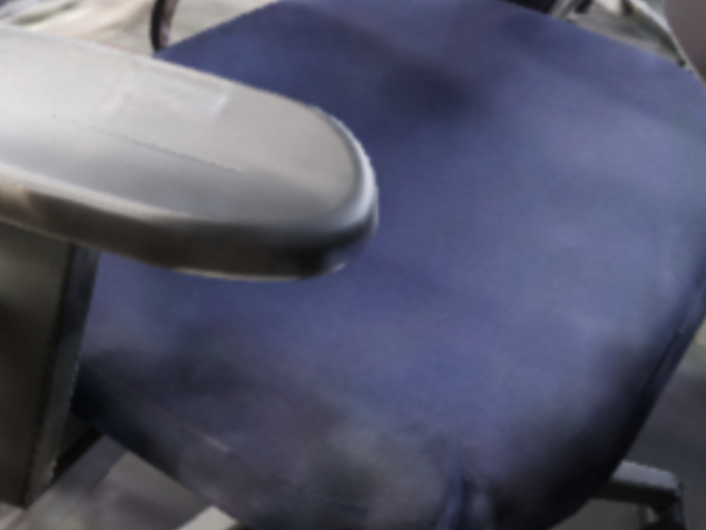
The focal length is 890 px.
depth of the blue chair at x=416, y=197:
54.5 cm
Euclidean the blue chair at x=416, y=197–the spot at pixel x=516, y=284:
9.2 cm
larger camera distance the spot at pixel x=231, y=351 or the spot at pixel x=93, y=166:
The spot at pixel x=231, y=351
camera depth of the spot at pixel x=550, y=141:
60.2 cm
the spot at pixel x=483, y=343 to the spot at pixel x=477, y=281 straight line:
4.6 cm
camera-to-spot at pixel x=477, y=281 distance:
49.1 cm
straight-line distance the spot at pixel x=231, y=351 to the spot at pixel x=110, y=9:
148.3 cm
